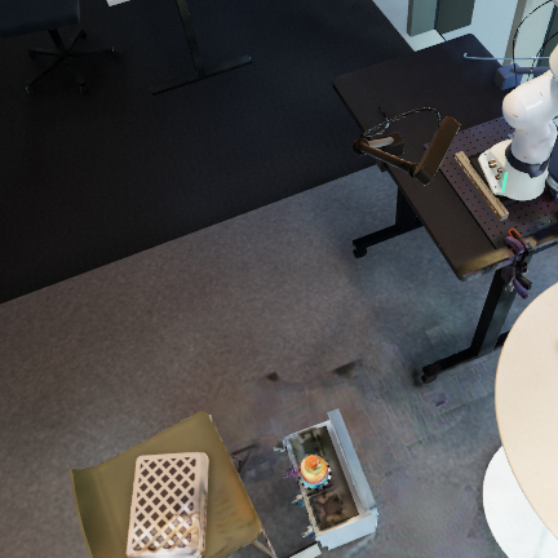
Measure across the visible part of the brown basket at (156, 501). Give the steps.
Real size ≈ 21.0 cm
Edges: (131, 503), (206, 506)
Size in pixels = √((206 − 131)² + (506 − 503)²) = 75 px
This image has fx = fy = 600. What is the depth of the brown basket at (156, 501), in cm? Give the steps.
Depth = focal length × real size / size in pixels = 600 × 21.0 / 75 = 168.0 cm
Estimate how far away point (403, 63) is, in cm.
221.1
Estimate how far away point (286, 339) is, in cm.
279.9
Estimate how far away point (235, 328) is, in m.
2.842
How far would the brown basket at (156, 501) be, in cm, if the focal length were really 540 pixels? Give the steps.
Depth = focal length × real size / size in pixels = 540 × 21.0 / 75 = 151.2 cm
